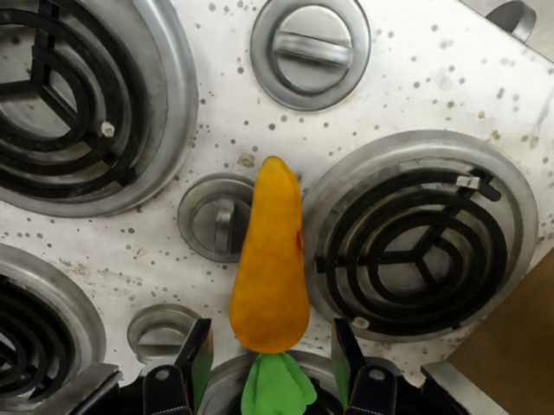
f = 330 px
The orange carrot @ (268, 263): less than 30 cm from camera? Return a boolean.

true

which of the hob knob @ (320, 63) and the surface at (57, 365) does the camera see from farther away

the surface at (57, 365)

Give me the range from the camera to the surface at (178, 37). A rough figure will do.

14 cm

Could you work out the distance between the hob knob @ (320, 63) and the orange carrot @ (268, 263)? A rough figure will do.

9 cm

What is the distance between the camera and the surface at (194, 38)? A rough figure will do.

15 cm

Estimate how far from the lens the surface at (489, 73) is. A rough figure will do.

16 cm

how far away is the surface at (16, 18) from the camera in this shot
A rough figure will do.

13 cm

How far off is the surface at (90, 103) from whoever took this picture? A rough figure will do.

15 cm

